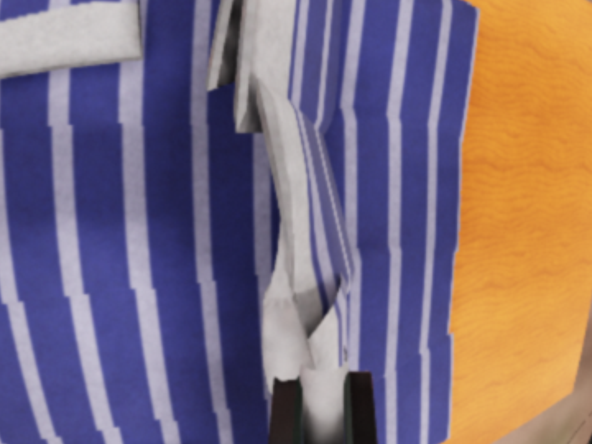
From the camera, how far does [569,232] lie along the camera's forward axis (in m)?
0.316

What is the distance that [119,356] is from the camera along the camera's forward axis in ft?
0.568

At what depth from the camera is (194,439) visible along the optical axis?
194mm

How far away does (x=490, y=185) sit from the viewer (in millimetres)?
262

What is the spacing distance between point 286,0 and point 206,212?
88mm

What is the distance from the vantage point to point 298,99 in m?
0.153

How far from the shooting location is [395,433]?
0.234 metres

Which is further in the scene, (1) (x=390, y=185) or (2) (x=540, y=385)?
(2) (x=540, y=385)

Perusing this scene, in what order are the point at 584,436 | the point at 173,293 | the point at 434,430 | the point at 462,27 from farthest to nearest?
the point at 584,436, the point at 434,430, the point at 462,27, the point at 173,293

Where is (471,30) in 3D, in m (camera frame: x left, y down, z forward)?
(-0.089, -0.101, 0.213)

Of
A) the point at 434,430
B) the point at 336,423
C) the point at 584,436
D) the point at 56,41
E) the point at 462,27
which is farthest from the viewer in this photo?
the point at 584,436

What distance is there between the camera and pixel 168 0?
160 millimetres

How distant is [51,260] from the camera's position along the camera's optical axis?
156 mm

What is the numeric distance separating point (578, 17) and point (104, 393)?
1.293ft

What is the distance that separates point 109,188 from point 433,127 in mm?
154

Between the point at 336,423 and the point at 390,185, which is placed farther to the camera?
the point at 390,185

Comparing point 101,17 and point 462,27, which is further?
point 462,27

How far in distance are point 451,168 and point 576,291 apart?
0.207 metres

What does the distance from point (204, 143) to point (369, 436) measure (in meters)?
0.127

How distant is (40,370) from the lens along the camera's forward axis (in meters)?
0.158

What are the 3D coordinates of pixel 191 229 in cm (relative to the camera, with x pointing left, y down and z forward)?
(4.1, 0.3, 18.0)

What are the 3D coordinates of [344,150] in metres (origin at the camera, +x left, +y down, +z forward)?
(-0.021, -0.031, 0.195)

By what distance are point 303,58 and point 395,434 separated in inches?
7.91
